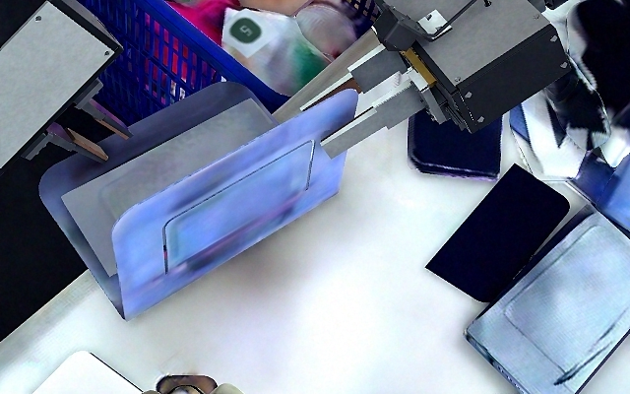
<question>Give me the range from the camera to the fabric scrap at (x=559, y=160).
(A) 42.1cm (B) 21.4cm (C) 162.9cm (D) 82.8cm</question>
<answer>(D) 82.8cm</answer>
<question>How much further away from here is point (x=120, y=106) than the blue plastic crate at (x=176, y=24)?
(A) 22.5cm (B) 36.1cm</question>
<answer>(B) 36.1cm</answer>
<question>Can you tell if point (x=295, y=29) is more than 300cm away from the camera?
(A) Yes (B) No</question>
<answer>(B) No</answer>
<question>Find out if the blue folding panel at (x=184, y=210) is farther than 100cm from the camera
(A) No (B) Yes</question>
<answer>(A) No</answer>
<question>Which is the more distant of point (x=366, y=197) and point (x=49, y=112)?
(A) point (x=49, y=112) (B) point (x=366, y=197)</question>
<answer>(B) point (x=366, y=197)</answer>
